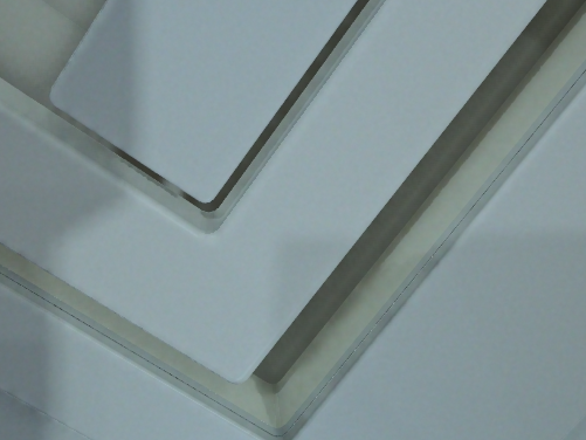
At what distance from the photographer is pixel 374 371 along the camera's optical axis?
63 millimetres

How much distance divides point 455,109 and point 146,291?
27 mm

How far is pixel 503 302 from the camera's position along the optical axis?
0.062m

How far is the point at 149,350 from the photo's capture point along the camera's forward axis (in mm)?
65

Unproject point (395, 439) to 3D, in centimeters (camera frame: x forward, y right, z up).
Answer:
(6.5, 0.9, -1.8)

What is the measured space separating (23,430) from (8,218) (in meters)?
0.019

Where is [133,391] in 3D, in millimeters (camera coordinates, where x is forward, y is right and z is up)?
(62, -13, -14)

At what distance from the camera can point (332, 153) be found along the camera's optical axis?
5.8 centimetres

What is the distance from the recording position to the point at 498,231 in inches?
2.37

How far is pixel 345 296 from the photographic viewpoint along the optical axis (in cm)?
7.2

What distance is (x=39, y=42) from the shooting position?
6.3 cm

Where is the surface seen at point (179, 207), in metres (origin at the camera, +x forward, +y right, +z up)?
(0.061, -0.009, 0.001)

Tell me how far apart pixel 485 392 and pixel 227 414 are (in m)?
0.021

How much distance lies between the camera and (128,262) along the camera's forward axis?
2.32 inches

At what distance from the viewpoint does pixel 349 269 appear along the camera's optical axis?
7.1 centimetres

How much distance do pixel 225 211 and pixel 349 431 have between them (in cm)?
2.1

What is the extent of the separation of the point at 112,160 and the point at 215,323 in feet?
0.049

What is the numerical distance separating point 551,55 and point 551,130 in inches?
0.40
